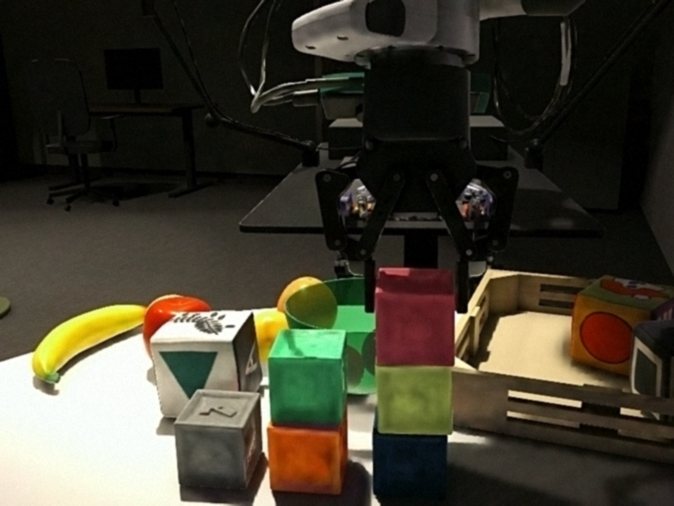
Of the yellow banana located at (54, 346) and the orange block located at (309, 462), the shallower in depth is the orange block.
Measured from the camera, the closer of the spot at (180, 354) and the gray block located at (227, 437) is the gray block located at (227, 437).
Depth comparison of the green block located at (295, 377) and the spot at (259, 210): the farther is the spot at (259, 210).
